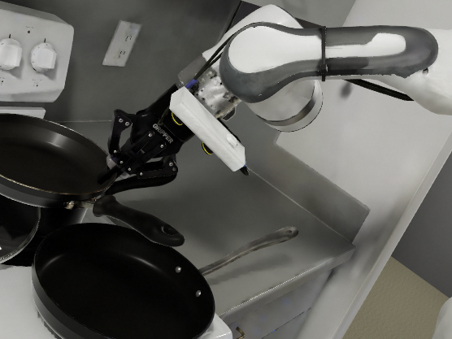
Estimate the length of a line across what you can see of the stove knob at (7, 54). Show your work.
True size ≈ 5.5 cm
Endpoints: (7, 38), (7, 69)
Apparent size = 69 - 38 = 31 px
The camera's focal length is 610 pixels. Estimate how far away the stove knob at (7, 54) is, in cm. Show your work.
Depth = focal length × true size / apparent size = 610 × 5.5 / 31 = 108.2 cm
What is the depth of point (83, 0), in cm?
126.3
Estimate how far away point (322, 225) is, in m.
1.57
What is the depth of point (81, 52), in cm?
133.4
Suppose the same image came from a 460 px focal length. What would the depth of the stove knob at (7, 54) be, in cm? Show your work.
Depth = focal length × true size / apparent size = 460 × 5.5 / 31 = 81.6 cm
